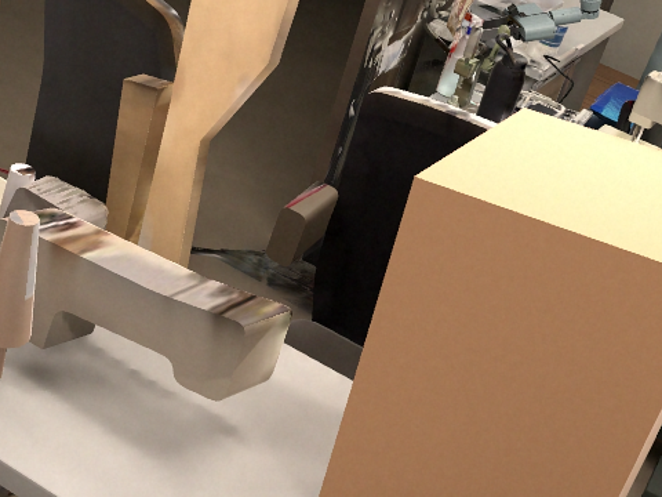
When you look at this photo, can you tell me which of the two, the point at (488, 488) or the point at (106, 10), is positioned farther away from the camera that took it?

The point at (106, 10)

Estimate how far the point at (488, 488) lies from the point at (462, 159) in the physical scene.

1.4 feet

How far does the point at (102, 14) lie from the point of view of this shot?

7.7 feet

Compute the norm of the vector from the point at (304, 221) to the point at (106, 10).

2.0 feet

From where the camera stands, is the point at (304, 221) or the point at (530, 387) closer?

The point at (530, 387)

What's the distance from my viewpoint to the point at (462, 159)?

4.7 feet

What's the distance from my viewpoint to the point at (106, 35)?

7.8 feet

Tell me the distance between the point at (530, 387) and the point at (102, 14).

4.5 feet

